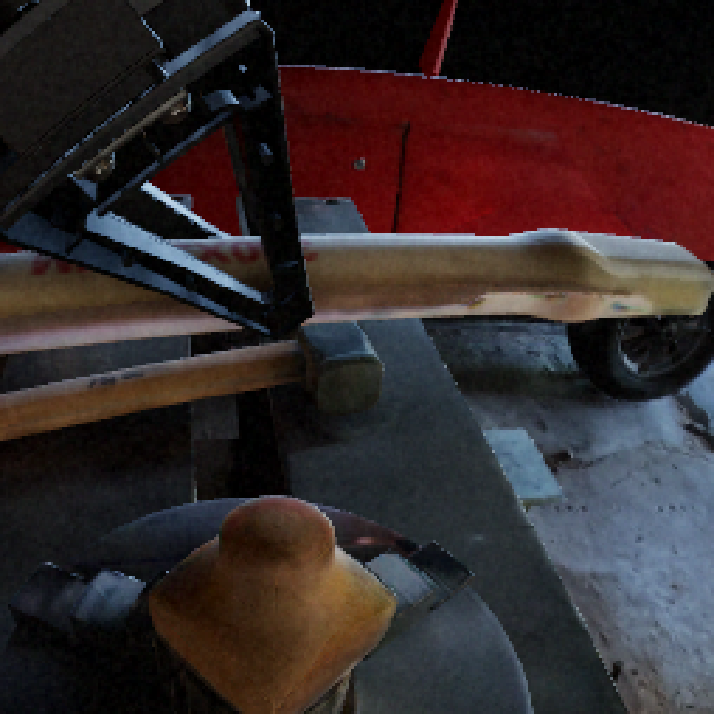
How wide do my fingers need to spread to hold the orange wooden block? -> 0.051 m.
Distance of the orange wooden block from the lens? -> 0.162 m.
